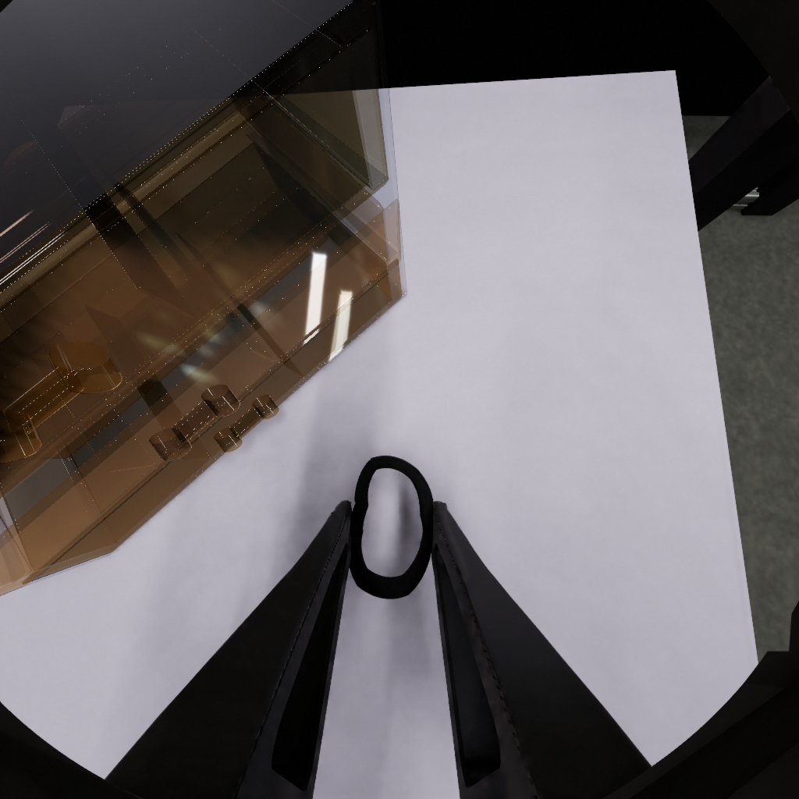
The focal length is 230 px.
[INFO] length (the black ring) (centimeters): 5.3
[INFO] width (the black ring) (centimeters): 3.2
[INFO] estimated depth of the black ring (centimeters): 8.9
